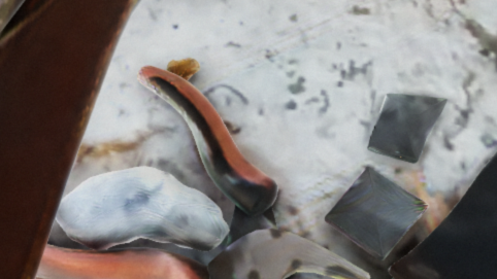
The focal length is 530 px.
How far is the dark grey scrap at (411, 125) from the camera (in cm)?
25.1
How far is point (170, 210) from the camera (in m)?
0.23
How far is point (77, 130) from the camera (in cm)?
19.7
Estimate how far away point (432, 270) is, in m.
0.21
